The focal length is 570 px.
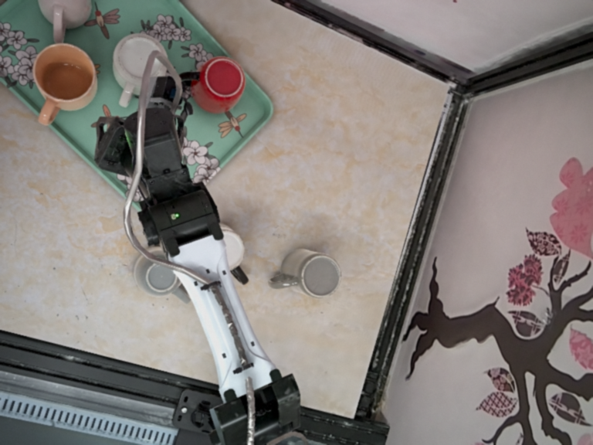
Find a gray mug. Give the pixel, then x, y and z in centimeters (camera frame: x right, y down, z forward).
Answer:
(303, 278), at (1.1, 9.4, 96.7)

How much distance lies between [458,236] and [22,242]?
0.79 m

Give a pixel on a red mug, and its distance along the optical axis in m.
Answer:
(221,73), 0.952 m

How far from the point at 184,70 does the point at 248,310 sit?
445mm

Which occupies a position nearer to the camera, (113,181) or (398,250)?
(113,181)

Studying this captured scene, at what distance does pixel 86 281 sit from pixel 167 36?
0.45 m

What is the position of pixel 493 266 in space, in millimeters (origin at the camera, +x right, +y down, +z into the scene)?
(345, 78, 1005)

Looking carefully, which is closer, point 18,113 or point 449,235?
point 18,113

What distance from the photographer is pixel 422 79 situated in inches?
45.77

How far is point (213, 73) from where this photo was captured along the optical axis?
3.110ft

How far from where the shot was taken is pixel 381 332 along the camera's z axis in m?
1.19

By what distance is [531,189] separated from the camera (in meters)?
0.97

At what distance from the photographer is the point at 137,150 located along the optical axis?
60.3 centimetres

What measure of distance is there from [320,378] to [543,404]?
0.42 m

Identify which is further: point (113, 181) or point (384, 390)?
point (384, 390)

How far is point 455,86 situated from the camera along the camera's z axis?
1.20 meters

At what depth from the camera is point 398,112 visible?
1.15 m

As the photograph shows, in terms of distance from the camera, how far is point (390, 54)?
45.52 inches

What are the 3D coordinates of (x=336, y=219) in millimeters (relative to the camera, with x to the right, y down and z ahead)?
(77, -5, 1109)
